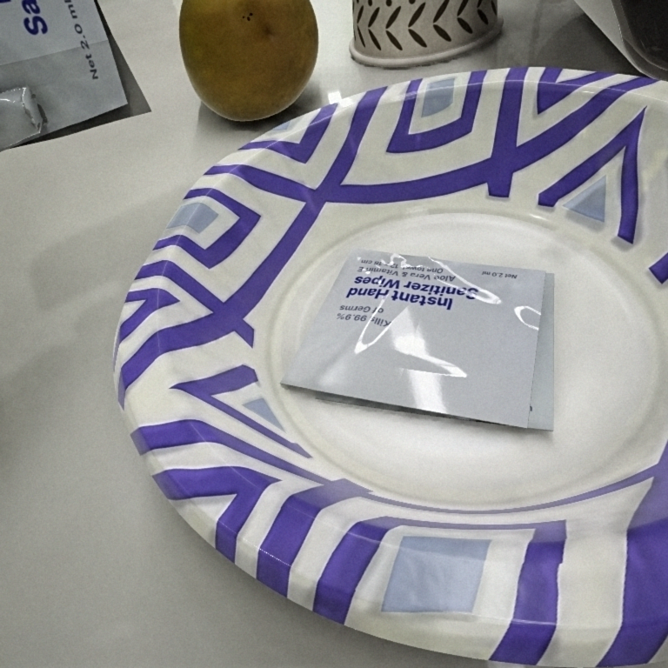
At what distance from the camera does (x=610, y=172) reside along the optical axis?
0.118 metres

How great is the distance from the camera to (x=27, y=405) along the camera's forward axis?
0.133 meters

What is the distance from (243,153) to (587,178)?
0.328 ft

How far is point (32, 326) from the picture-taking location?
0.516 ft

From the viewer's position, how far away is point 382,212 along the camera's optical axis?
0.150m

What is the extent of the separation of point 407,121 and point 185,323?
9.6cm

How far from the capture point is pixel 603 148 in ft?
0.389

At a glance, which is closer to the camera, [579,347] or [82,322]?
[579,347]

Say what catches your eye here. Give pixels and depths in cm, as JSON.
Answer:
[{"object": "wipe packet", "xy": [450, 340], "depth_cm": 11.1}]

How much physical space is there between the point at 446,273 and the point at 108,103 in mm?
97

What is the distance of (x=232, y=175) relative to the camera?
125 mm

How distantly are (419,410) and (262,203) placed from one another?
0.076 metres

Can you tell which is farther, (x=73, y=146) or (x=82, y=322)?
(x=73, y=146)

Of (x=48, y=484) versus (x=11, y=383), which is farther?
(x=11, y=383)

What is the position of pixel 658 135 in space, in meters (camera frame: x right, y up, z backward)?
(0.080, 0.049, -0.107)

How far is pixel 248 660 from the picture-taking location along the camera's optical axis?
0.081m

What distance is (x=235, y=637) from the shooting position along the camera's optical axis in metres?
0.084

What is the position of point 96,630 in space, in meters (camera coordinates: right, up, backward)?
(-0.049, -0.061, -0.089)
